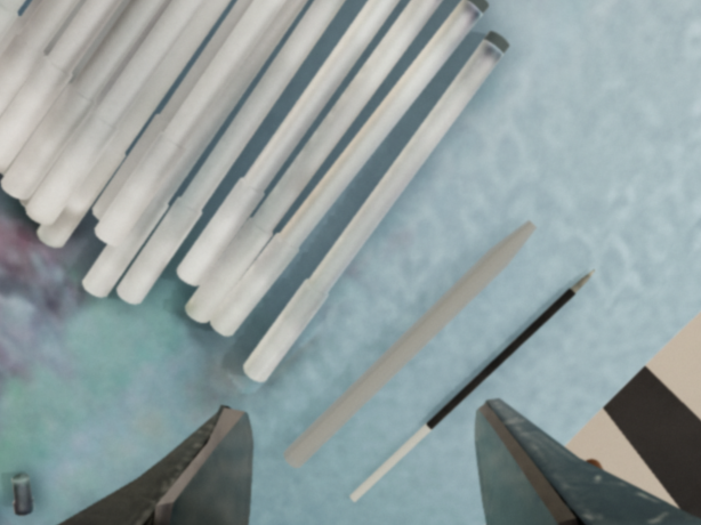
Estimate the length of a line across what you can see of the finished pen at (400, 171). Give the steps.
Actual size: about 14.8 cm
Edges: (251, 377), (501, 34)
Size in the image = sqrt((501 - 251)^2 + (377 - 34)^2) = 424 px
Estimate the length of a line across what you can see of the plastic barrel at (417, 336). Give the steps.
Actual size: about 12.7 cm
Edges: (288, 463), (532, 223)
Size in the image = sqrt((532 - 288)^2 + (463 - 223)^2) = 342 px
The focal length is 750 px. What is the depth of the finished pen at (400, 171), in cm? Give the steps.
Depth = focal length * actual size / size in the image = 750 * 14.8 / 424 = 26.2 cm
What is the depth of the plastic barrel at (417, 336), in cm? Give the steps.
Depth = focal length * actual size / size in the image = 750 * 12.7 / 342 = 27.9 cm
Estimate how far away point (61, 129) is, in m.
0.244
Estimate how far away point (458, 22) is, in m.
0.244
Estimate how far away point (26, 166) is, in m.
0.246
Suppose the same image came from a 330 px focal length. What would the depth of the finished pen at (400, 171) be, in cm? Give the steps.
Depth = focal length * actual size / size in the image = 330 * 14.8 / 424 = 11.5 cm
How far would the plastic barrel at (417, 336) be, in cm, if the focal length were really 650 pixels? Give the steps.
Depth = focal length * actual size / size in the image = 650 * 12.7 / 342 = 24.1 cm
